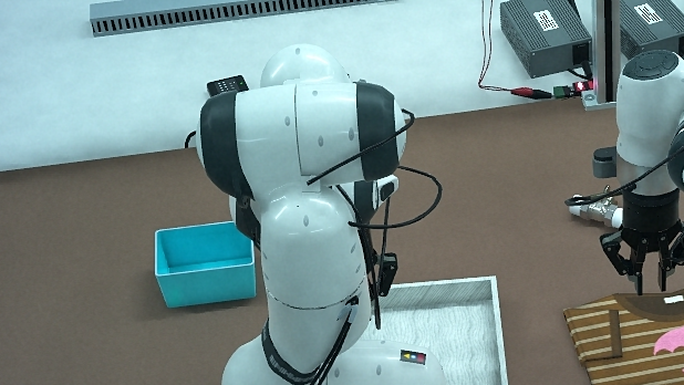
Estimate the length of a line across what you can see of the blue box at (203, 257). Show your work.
True span ≈ 12.5 cm
Edge pixels: (200, 224), (209, 302)
Span in pixels = √((209 − 200)² + (302 − 224)²) = 79 px
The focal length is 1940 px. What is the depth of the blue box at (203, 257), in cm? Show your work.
Distance = focal length × true span ÷ span in pixels = 1940 × 12.5 ÷ 79 = 307.0 cm
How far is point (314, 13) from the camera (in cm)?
351.3
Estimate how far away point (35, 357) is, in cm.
283.9
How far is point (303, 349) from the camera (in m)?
2.11
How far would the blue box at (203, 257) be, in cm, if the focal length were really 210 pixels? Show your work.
Distance = focal length × true span ÷ span in pixels = 210 × 12.5 ÷ 79 = 33.2 cm
